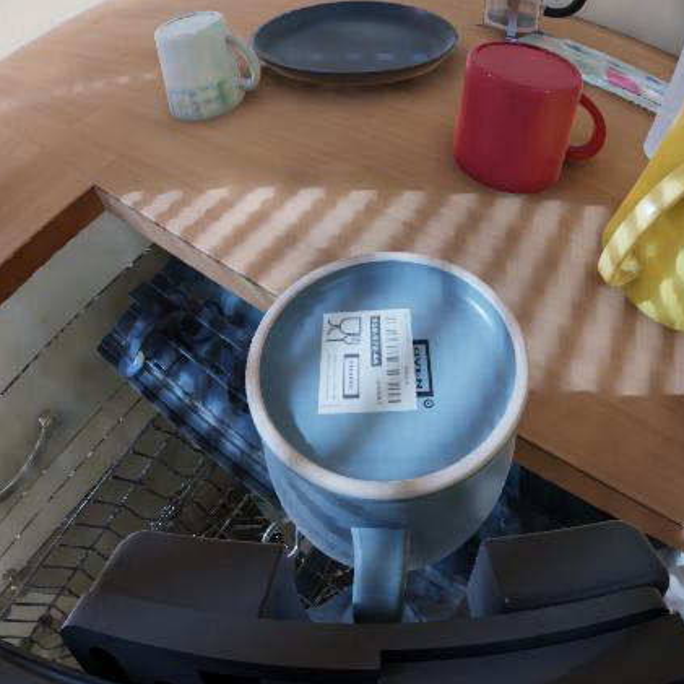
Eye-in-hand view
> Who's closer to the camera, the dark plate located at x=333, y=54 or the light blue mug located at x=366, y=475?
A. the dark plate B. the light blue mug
B.
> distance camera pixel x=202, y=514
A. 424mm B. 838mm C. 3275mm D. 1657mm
B.
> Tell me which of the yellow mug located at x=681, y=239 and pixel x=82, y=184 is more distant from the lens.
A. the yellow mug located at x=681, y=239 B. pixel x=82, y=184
B.
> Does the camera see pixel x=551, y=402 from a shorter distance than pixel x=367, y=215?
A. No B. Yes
B.
